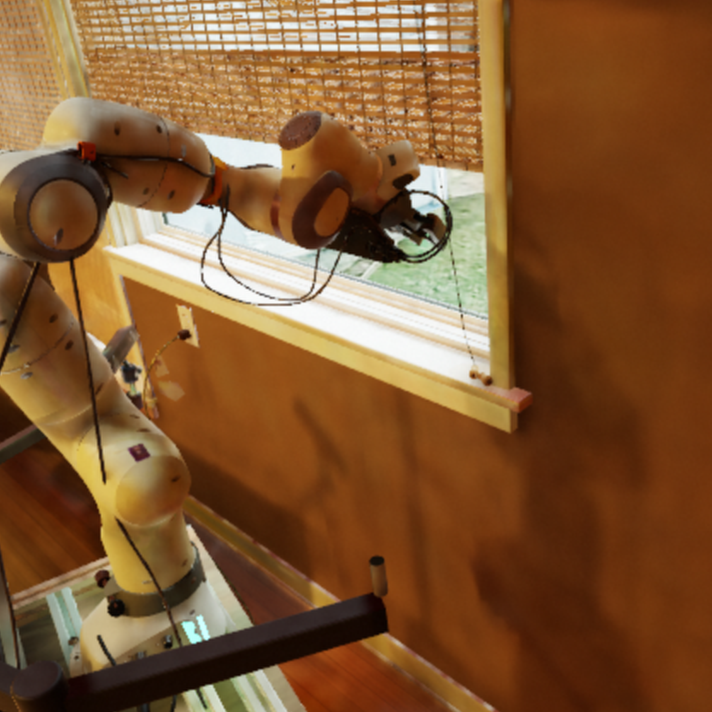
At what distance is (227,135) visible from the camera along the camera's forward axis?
5.818 feet

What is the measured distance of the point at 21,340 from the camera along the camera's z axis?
2.715 ft

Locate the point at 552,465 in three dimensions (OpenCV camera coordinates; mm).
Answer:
(345, 192, 1364)

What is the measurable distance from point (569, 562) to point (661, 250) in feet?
2.119

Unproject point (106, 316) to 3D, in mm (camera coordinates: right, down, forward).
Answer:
(-849, -133, 2693)

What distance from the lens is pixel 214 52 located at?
1.642 meters

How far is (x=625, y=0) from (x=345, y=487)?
4.167ft

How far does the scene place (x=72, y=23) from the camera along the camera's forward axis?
2.048 m

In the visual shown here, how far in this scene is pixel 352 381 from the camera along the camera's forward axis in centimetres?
171.6

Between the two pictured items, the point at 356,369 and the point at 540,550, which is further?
the point at 356,369

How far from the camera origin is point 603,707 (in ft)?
4.990

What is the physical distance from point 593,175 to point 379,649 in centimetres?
148.0

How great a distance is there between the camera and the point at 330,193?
106.5 cm

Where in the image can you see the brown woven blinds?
[157,60]

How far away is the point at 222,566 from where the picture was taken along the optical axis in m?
2.502

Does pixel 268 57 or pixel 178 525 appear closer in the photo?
pixel 178 525

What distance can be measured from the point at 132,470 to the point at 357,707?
1.343 m

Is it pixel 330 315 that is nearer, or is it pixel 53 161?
pixel 53 161
